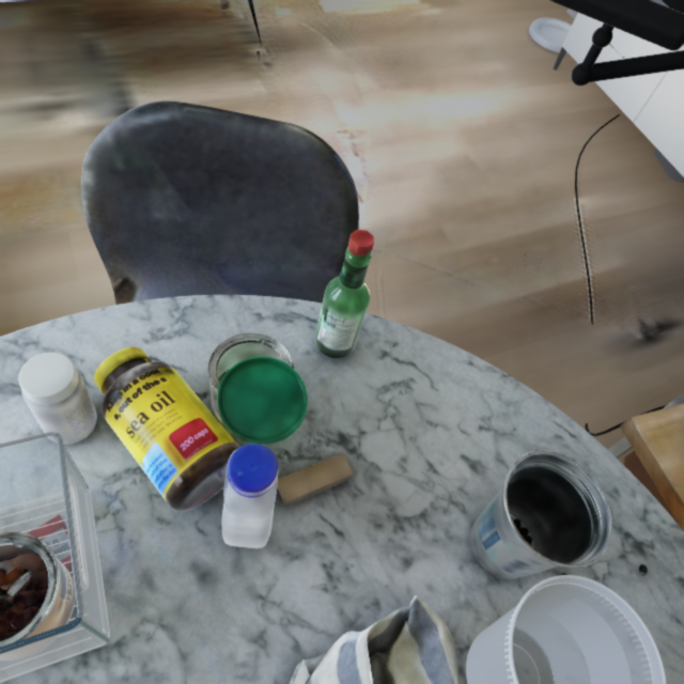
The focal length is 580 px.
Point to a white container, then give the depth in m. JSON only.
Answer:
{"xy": [83, 418], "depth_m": 0.556}

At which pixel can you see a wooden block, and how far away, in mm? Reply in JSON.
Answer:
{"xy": [317, 475], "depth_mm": 585}

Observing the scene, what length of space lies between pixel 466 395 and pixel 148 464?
0.362m

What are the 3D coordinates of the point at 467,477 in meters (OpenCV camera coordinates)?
(0.135, 0.146, 0.626)

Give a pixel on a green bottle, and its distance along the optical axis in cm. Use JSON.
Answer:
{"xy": [342, 299], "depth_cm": 60.0}

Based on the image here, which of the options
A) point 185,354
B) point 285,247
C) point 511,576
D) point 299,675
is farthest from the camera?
point 285,247

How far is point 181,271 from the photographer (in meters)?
0.985

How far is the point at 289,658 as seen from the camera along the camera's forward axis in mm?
504

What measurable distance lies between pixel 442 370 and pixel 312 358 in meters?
0.158

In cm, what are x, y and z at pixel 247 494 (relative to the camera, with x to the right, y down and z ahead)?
(-7.3, 11.8, 44.9)

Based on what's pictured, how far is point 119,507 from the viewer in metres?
0.550

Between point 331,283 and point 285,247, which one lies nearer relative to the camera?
point 331,283

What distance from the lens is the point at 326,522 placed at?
575 mm

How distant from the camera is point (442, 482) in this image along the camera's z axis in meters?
0.618

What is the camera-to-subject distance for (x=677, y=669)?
0.552 meters

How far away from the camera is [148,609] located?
507 millimetres

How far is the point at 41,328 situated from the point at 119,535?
25.4cm

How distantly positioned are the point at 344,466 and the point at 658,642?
34.7 centimetres

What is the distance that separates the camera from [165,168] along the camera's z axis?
0.845 m

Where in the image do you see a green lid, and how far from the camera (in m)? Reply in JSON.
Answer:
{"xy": [245, 408], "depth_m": 0.554}

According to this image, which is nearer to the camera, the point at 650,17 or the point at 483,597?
the point at 483,597
